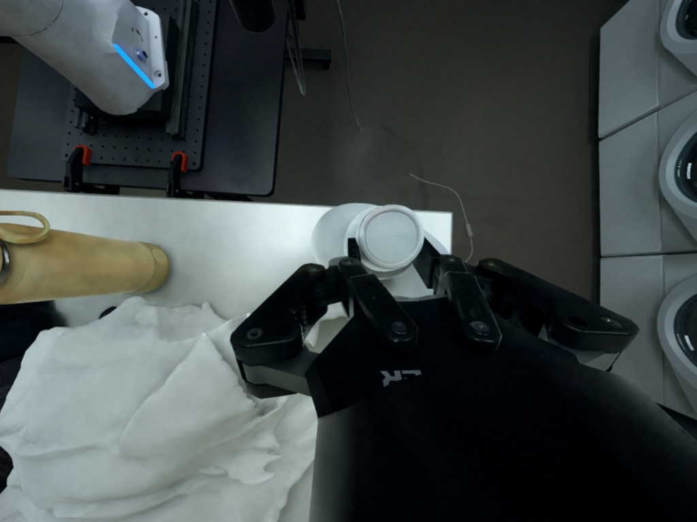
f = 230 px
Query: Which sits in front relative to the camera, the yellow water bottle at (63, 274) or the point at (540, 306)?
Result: point at (540, 306)
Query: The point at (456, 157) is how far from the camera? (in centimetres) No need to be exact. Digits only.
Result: 141
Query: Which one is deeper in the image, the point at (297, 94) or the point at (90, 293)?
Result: point at (297, 94)
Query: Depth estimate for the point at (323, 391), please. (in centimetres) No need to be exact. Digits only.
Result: 6
